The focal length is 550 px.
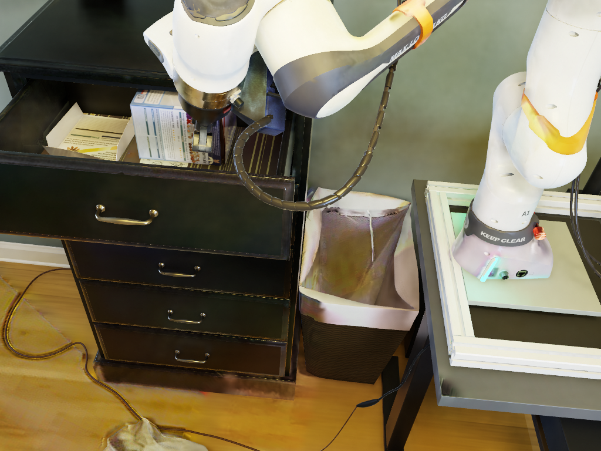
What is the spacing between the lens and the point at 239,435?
1.779 meters

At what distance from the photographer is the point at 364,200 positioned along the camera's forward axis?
187.1 centimetres

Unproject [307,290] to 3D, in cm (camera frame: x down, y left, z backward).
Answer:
(19.0, -2.1, -158.7)

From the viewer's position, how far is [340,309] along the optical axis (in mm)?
1561

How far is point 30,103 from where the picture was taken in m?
1.123

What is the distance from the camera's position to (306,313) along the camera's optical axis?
5.353 feet

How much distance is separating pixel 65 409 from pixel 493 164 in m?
1.563

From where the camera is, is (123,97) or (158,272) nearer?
(123,97)

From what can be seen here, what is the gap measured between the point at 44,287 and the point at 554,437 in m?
1.853

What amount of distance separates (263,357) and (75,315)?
0.820 metres

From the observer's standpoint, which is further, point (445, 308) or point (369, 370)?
point (369, 370)

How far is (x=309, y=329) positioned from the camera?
5.583 ft

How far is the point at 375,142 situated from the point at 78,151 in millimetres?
817

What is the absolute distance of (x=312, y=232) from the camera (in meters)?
1.759

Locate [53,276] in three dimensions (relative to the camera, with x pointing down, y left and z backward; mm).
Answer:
(204, 994, -2206)

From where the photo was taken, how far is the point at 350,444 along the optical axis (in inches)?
70.06

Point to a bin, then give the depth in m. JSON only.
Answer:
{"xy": [380, 283], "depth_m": 2.075}
